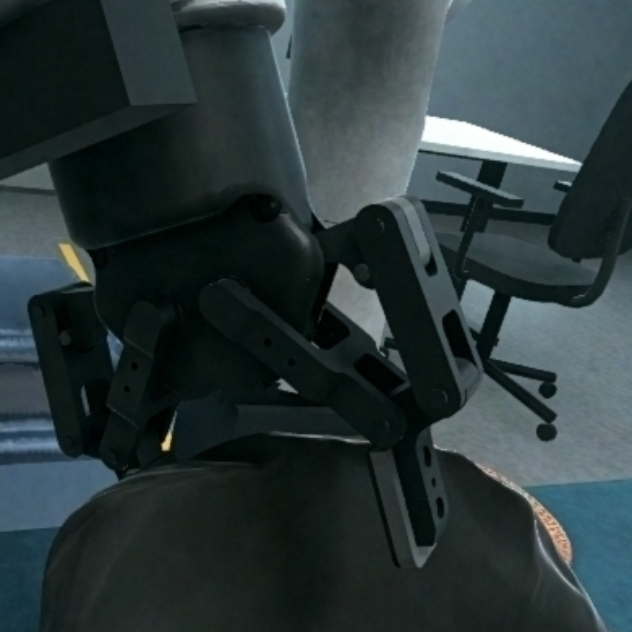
Q: dist pixel (477, 362) to pixel (25, 397) (centimeters)?
A: It comes to 46.6 cm.
Q: dist pixel (78, 214) to pixel (328, 333) (centimeters)?
A: It comes to 8.4 cm.
Q: dist pixel (472, 357) to pixel (136, 392) (centimeters)?
A: It comes to 10.3 cm.
Q: How far away does pixel (78, 214) sit from the point where this was shot (centimeters)?
A: I'd estimate 22.5 cm.
Q: depth from camera for pixel (328, 333)
(in centimeters)
A: I'd estimate 25.5 cm.
Q: Tell me the distance between the camera and pixel (472, 357). (in centimeters)
A: About 23.3 cm from the camera.
Q: Looking at this photo, what's the depth of pixel (263, 161) (centimeters)?
A: Depth: 22.4 cm.
